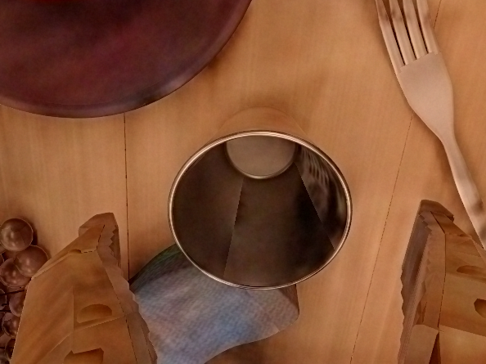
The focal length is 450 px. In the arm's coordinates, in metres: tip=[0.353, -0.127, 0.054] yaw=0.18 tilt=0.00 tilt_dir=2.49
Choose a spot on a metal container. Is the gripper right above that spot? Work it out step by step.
Metal container: pixel (255, 189)
Where the gripper would land: (261, 143)
Error right in the picture: about -0.003 m
Error up in the picture: about -0.023 m
Picture right, in the arm's axes = (cos(yaw), sin(yaw)) = (cos(0.18), sin(0.18)) = (0.984, 0.179)
Picture up, in the arm's axes = (-sin(yaw), cos(yaw)) = (-0.179, 0.984)
Move = error right * picture right + error up * picture up = -0.003 * (0.984, 0.179) + (-0.023) * (-0.179, 0.984) = (0.001, -0.023) m
Goal = tip + move = (0.353, -0.127) + (0.001, -0.023) = (0.354, -0.150) m
Distance to move = sqrt(0.001^2 + (-0.023)^2) = 0.023 m
Lined up (within 0.02 m)? 0.023 >= 0.02, so no
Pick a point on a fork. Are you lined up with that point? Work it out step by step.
Fork: pixel (414, 77)
Where the gripper would land: (261, 143)
Error right in the picture: about 0.077 m
Error up in the picture: about 0.036 m
Picture right, in the arm's axes = (cos(yaw), sin(yaw)) = (cos(0.18), sin(0.18)) = (0.984, 0.179)
Picture up, in the arm's axes = (-sin(yaw), cos(yaw)) = (-0.179, 0.984)
Move = error right * picture right + error up * picture up = 0.077 * (0.984, 0.179) + 0.036 * (-0.179, 0.984) = (0.069, 0.049) m
Goal = tip + move = (0.353, -0.127) + (0.069, 0.049) = (0.422, -0.078) m
Distance to move = sqrt(0.069^2 + 0.049^2) = 0.085 m
Lined up (within 0.02 m)? 0.085 >= 0.02, so no
